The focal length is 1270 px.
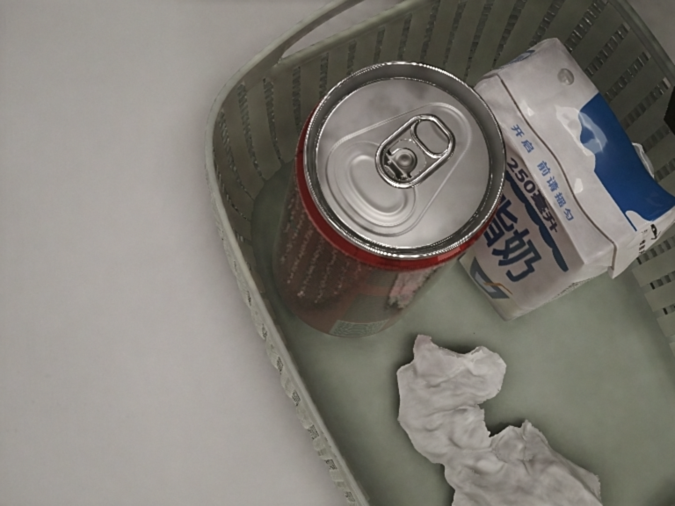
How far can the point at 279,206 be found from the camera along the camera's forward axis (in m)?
0.48

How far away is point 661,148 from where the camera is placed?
433 millimetres

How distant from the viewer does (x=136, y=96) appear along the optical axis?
0.48 metres

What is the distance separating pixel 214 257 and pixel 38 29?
11.1cm

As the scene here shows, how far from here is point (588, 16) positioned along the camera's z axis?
42.7 centimetres

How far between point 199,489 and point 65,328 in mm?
76

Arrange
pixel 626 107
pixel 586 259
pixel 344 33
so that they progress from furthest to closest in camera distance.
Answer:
pixel 626 107
pixel 344 33
pixel 586 259

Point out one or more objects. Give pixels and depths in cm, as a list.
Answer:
- drink can (383, 201): 33.1 cm
- crumpled white tissue (436, 388): 44.8 cm

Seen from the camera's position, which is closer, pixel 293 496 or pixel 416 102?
pixel 416 102

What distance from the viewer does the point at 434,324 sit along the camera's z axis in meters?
0.47

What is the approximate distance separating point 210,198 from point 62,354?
7.9cm

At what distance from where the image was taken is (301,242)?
1.193 ft

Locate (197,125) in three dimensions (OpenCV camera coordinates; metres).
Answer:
(-0.053, -0.049, 0.482)

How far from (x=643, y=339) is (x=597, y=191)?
11.9 cm

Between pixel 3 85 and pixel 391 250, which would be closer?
pixel 391 250

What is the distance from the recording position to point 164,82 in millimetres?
485

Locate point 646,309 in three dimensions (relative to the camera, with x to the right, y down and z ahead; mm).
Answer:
(117, 21, 480)

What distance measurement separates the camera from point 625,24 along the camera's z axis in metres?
0.51
